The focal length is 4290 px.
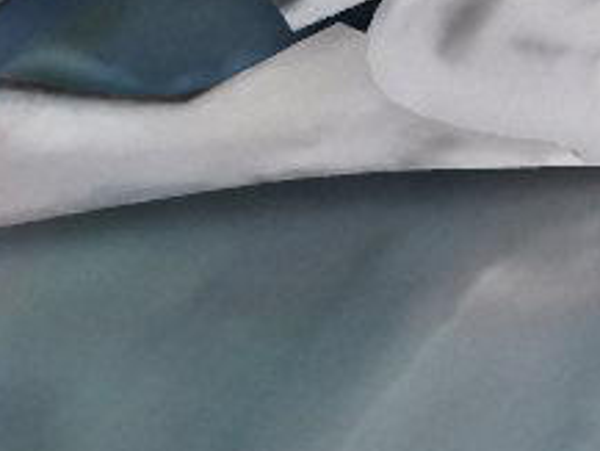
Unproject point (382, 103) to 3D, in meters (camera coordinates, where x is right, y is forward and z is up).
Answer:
(0.020, 1.024, 0.029)

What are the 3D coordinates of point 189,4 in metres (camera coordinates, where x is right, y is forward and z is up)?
(-0.028, 1.086, 0.056)

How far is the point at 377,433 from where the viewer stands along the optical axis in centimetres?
96.4

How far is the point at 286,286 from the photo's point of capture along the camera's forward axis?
100.6cm

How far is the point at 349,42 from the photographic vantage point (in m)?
1.047

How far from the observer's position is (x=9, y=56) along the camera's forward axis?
1.095 meters

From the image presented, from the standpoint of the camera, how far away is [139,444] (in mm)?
986

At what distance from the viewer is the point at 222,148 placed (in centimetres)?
103.2

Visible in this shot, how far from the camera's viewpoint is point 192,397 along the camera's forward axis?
3.251 feet

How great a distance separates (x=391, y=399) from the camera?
970mm

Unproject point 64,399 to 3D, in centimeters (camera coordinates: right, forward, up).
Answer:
(-5.5, 100.4, -4.1)

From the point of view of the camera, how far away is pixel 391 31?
1033 millimetres
